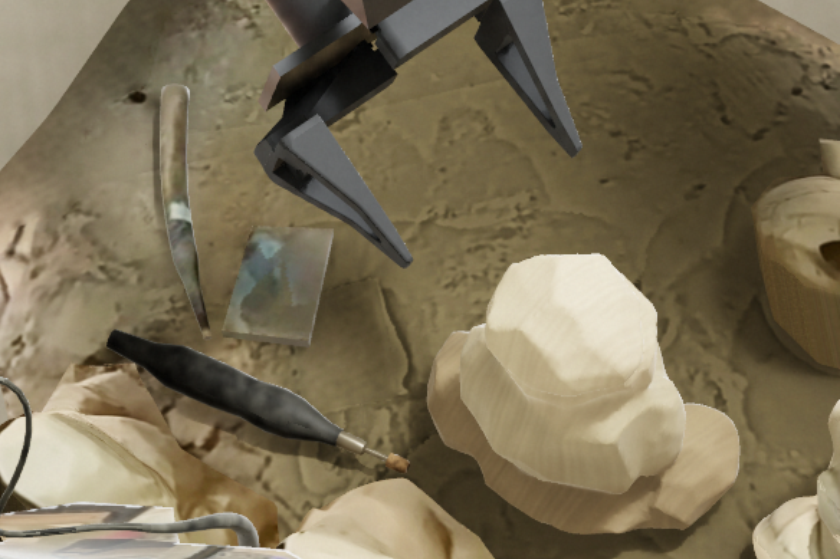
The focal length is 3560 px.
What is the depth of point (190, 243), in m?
1.748
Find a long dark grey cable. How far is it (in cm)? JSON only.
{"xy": [252, 539], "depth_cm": 143.6}
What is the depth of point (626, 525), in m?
1.642
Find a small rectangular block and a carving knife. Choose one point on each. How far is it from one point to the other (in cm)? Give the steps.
Small rectangular block: pixel (289, 311), depth ≈ 173.0 cm
Carving knife: pixel (183, 245), depth ≈ 174.6 cm
Offset across the image ≈ 6.1 cm
Depth offset = 174.6 - 173.0 = 1.6 cm
Straight-line distance = √(offset across the image² + depth offset²) = √(6.1² + 1.6²) = 6.3 cm
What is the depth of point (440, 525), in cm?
162.3
